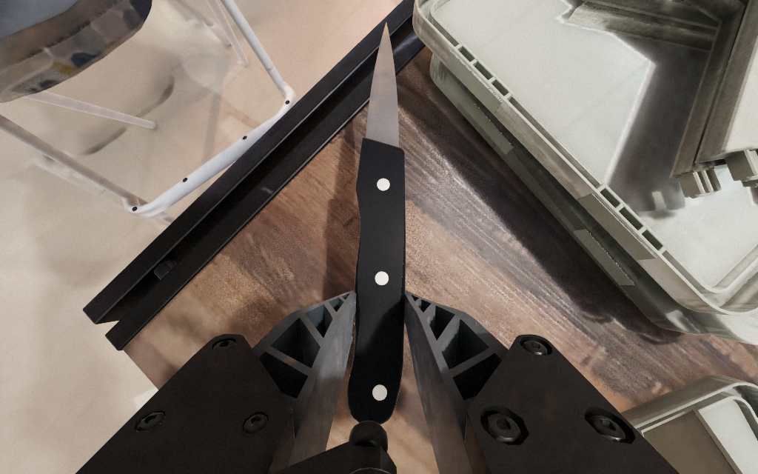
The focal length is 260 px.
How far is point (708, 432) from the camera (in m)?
0.14
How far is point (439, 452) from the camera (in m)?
0.06
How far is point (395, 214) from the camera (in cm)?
11.2
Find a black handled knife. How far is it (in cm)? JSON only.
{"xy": [387, 275], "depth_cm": 10.8}
